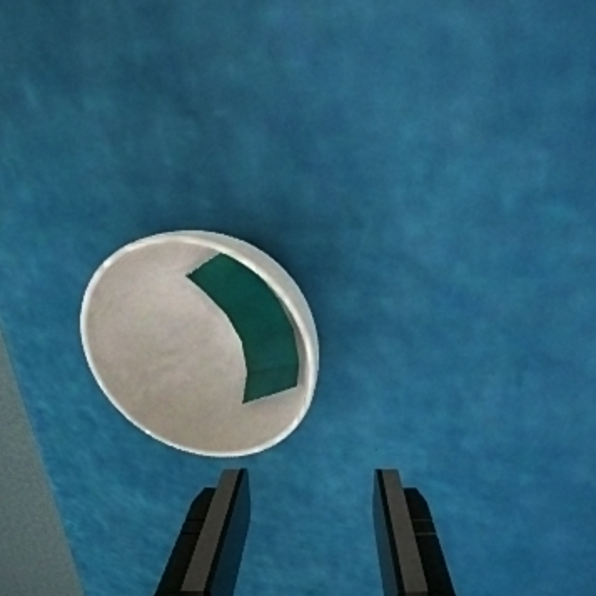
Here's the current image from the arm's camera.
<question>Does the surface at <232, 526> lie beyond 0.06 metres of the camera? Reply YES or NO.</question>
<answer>YES</answer>
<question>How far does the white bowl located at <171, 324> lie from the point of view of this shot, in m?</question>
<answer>around 0.238 metres</answer>
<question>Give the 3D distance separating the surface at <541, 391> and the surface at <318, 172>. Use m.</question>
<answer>around 0.177 metres</answer>
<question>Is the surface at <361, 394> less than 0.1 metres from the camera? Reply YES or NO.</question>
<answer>NO</answer>
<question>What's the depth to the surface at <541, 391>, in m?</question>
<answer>around 0.215 metres</answer>
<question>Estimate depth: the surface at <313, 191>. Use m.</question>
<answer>around 0.205 metres</answer>
